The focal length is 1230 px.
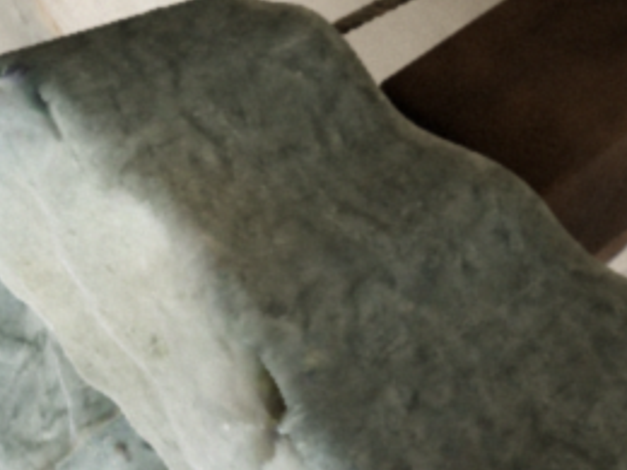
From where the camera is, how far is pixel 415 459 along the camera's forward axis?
304 millimetres

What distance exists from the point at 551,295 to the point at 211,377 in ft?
0.316

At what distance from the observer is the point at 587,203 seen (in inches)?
15.99

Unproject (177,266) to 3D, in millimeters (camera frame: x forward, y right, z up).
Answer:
(315, -35, -8)

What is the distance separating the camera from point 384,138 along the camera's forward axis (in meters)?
0.358

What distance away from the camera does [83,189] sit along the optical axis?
0.324m

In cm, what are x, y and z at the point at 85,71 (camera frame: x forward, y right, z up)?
(32.9, -6.1, 4.4)

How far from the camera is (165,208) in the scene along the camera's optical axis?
315 mm

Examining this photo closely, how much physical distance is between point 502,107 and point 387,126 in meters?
0.053

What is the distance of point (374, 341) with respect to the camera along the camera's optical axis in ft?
1.042

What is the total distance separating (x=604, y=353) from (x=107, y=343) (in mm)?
145

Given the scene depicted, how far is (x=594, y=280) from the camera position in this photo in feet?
1.142

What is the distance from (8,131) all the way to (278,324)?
0.312 ft

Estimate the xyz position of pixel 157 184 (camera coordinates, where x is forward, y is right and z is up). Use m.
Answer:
(0.317, -0.040, 0.013)

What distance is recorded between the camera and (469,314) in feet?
1.085

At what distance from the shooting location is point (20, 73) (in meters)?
0.326
